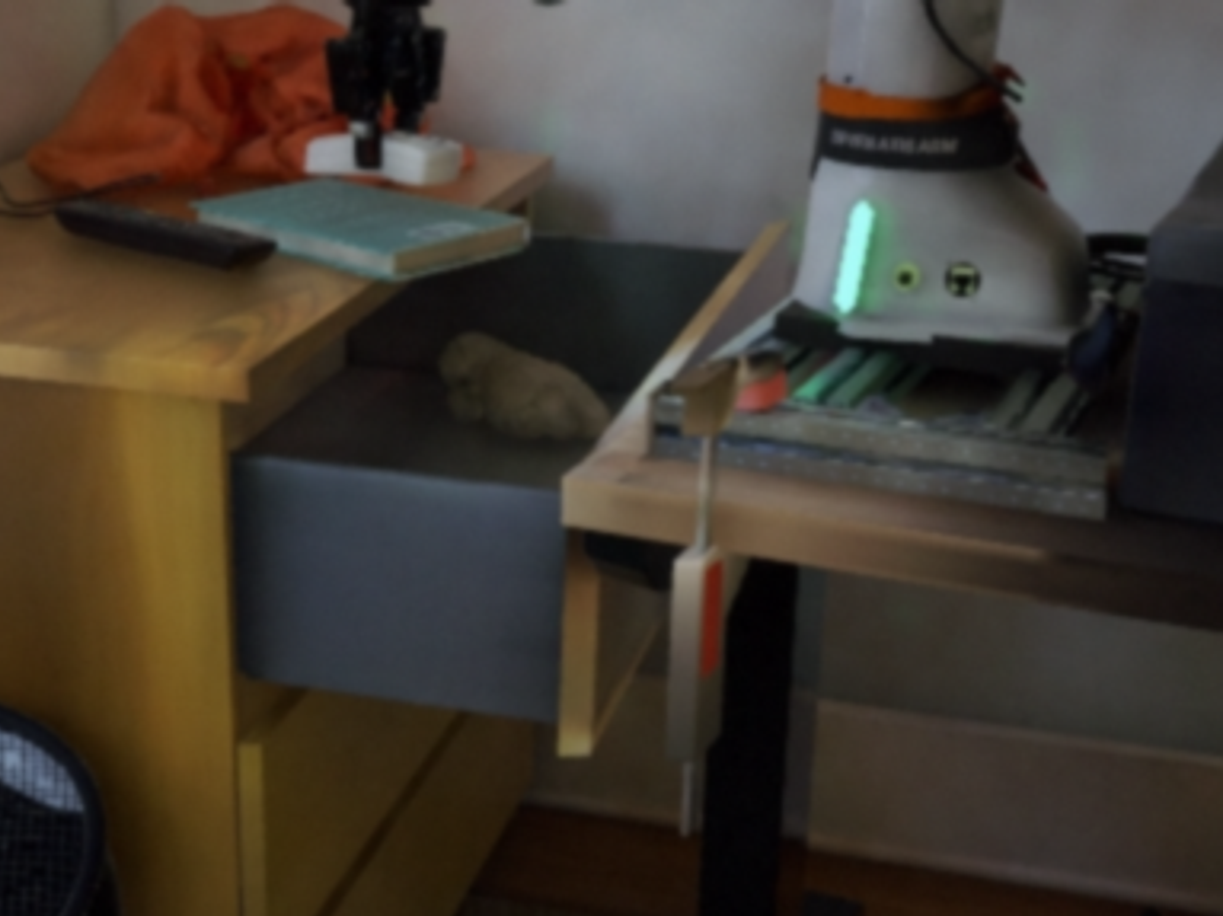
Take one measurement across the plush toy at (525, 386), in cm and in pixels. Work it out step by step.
Real span ~ 7.7 cm
Edge pixels: (510, 436), (535, 357)
Span in pixels = sqrt((535 - 510)**2 + (436 - 357)**2) = 83 px
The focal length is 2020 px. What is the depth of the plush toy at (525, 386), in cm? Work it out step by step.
Distance = focal length * real span / span in pixels = 2020 * 7.7 / 83 = 187.4 cm
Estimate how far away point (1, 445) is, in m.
1.407
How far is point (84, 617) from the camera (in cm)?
144.4
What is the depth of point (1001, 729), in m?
2.194
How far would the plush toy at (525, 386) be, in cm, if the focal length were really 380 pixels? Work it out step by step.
Distance = focal length * real span / span in pixels = 380 * 7.7 / 83 = 35.3 cm
